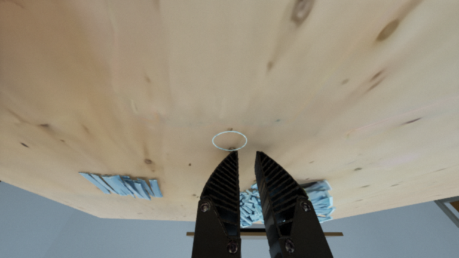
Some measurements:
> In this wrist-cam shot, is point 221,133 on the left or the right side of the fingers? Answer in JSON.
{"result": "left"}
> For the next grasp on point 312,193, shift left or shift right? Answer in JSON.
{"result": "right"}
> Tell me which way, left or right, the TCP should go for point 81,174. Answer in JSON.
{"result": "left"}
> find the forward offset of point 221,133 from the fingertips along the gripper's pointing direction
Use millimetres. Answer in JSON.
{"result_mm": 8}
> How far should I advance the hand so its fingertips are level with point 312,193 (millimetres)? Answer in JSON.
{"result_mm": 8}
